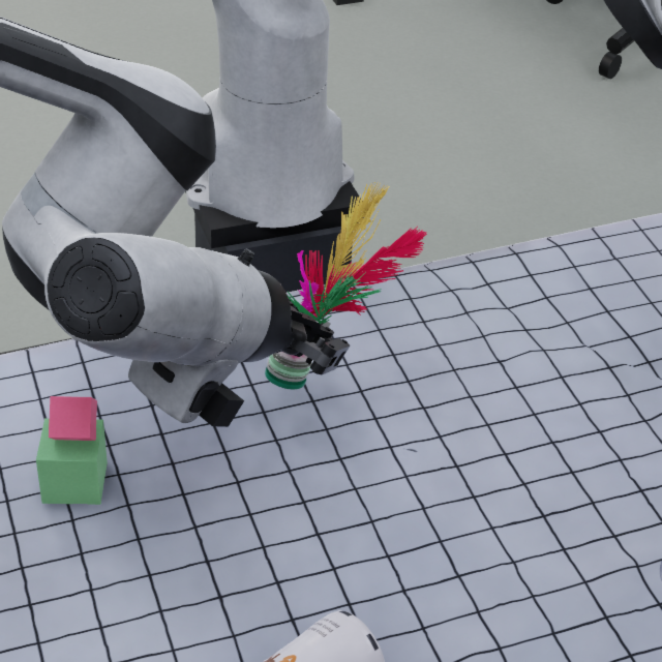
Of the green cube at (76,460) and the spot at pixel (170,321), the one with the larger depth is the green cube at (76,460).
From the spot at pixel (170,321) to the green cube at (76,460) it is 25 centimeters.
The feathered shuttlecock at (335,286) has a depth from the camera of 113 centimeters.
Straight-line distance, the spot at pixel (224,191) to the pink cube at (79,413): 40 centimeters.
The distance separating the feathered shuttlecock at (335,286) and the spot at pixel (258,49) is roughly 31 centimeters.
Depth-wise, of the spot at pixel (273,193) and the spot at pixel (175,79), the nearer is the spot at pixel (175,79).
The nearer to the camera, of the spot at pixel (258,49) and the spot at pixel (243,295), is the spot at pixel (243,295).
